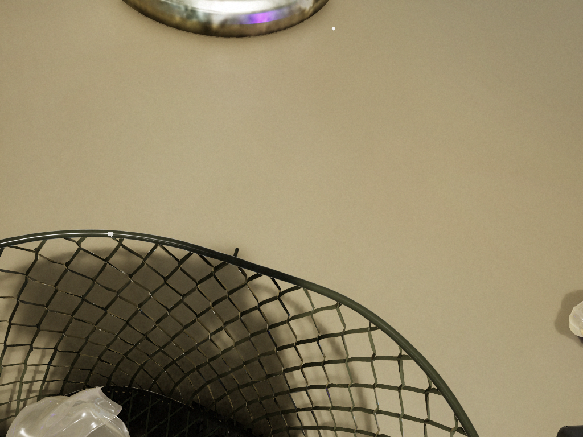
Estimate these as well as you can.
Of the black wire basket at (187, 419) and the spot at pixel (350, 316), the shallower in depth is the black wire basket at (187, 419).
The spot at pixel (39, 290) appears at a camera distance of 269mm.
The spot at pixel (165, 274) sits 282mm from the camera.
